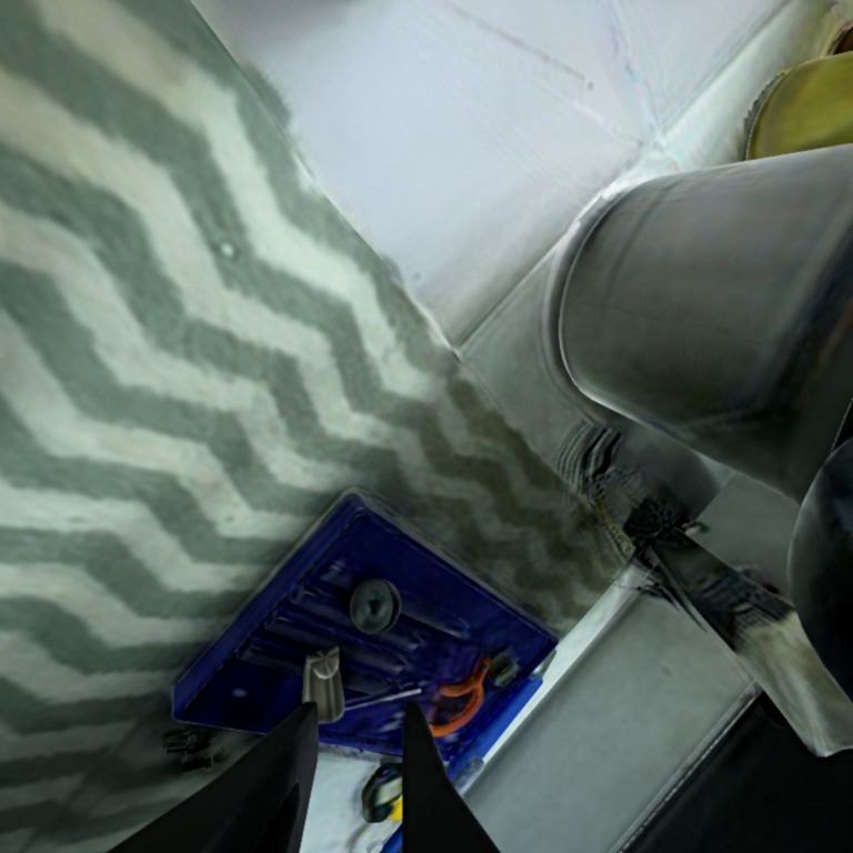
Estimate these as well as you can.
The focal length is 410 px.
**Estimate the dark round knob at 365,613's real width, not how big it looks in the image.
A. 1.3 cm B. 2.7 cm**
A. 1.3 cm

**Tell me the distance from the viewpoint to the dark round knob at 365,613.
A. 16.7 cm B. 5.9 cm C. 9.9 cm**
C. 9.9 cm

